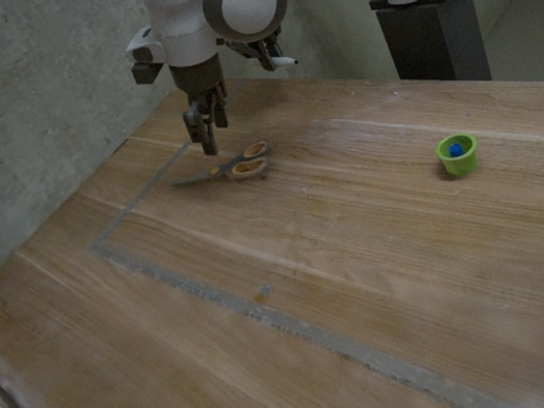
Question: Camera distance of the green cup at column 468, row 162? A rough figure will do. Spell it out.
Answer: sixty-eight centimetres

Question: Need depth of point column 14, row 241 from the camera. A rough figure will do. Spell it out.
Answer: one hundred twelve centimetres

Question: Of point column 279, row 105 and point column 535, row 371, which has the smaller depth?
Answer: point column 535, row 371

